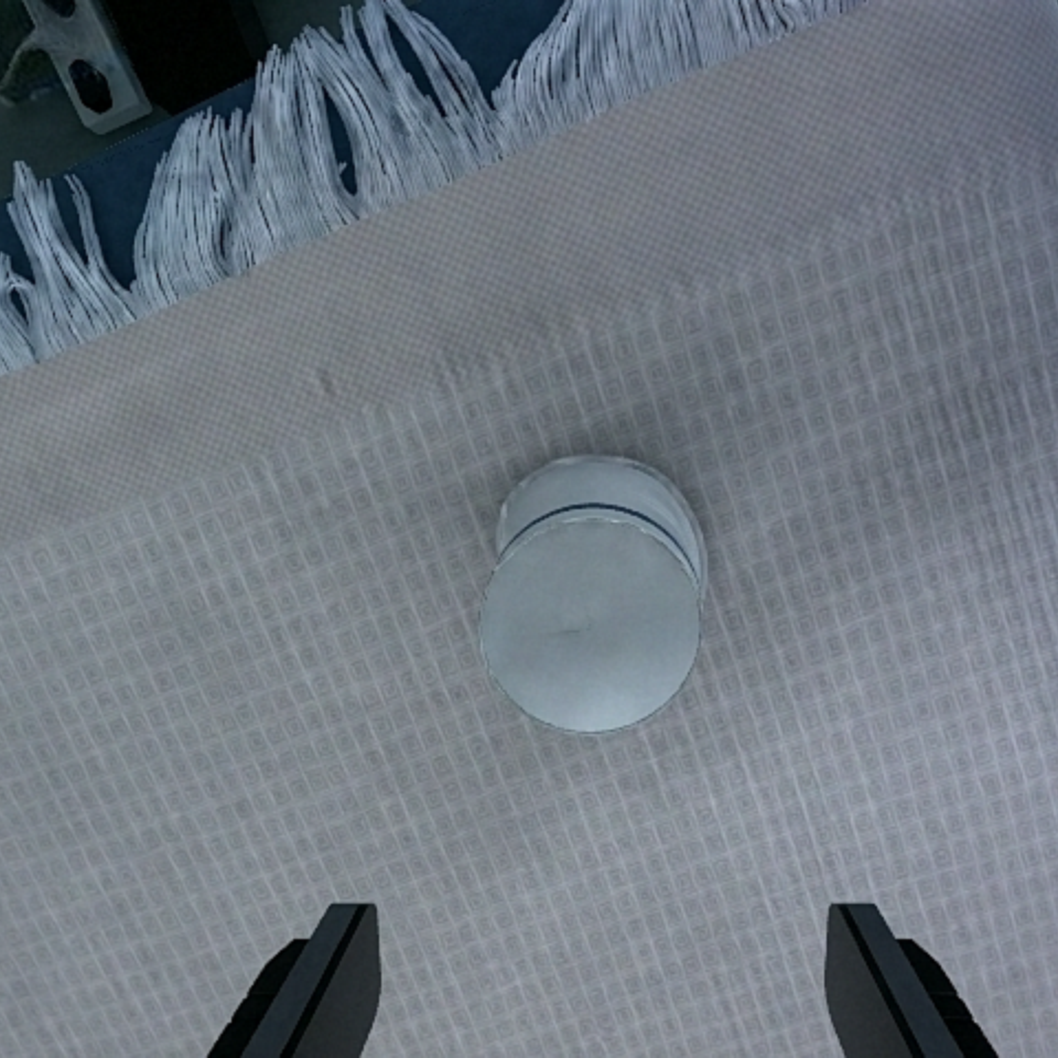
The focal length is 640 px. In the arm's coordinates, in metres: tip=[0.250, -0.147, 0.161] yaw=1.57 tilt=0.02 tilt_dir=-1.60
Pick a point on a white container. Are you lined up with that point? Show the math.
White container: at (631, 576)
Going straight down, the gripper lands at: (610, 683)
Offset right in the picture ≈ 0.005 m
Offset up in the picture ≈ 0.059 m
Picture right, in the arm's axes = (cos(yaw), sin(yaw)) = (cos(1.57), sin(1.57)) = (0.001, 1.000)
Picture up, in the arm's axes = (-sin(yaw), cos(yaw)) = (-1.000, 0.001)
Move = offset right × picture right + offset up × picture up = 0.005 × (0.001, 1.000) + 0.059 × (-1.000, 0.001) = (-0.059, 0.005) m
Goal = tip + move = (0.250, -0.147) + (-0.059, 0.005) = (0.191, -0.142) m
Distance to move = √((-0.059)² + 0.005²) = 0.059 m
Lined up (within 0.02 m)? 0.059 ≥ 0.02, so no
